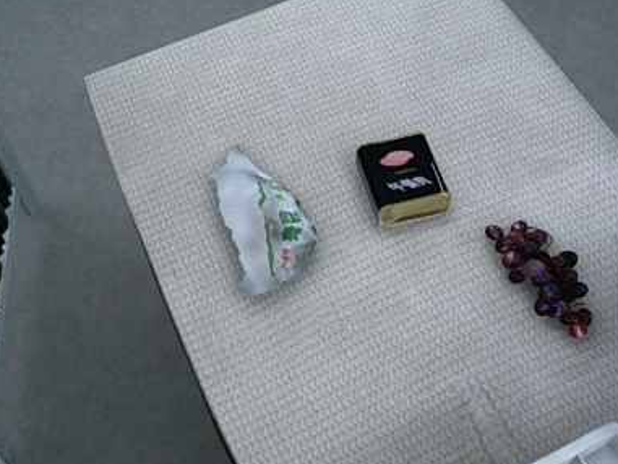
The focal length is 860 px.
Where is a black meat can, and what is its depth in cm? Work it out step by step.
Location: (386, 171)
Edges: (387, 138), (417, 220)
Apparent size = √((417 - 387)² + (220 - 138)²) = 87 px
Real size ≈ 10.7 cm
Distance = focal length × real size / apparent size = 860 × 10.7 / 87 = 105.8 cm
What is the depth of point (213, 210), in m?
1.092
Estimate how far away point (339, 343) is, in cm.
98.2
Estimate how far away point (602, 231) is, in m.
1.036
